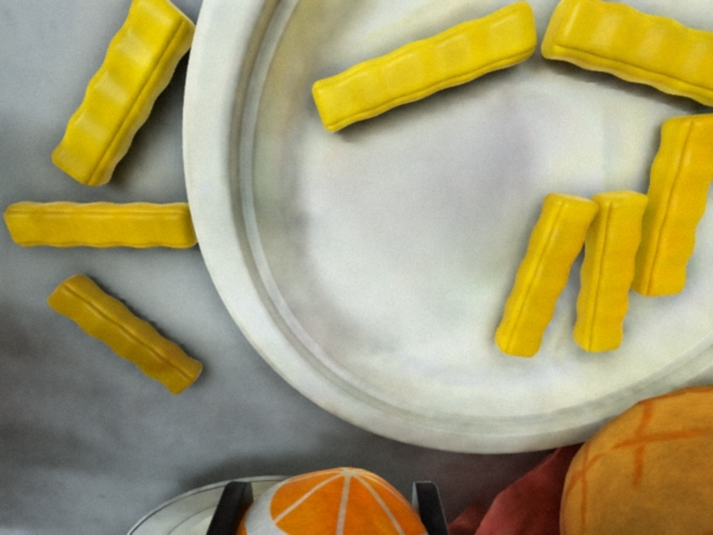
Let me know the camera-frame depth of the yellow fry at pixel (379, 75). 8.3 cm
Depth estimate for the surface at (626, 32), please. 8.0 cm
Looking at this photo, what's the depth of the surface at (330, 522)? 8.2 cm
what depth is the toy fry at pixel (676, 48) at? 8.2 cm
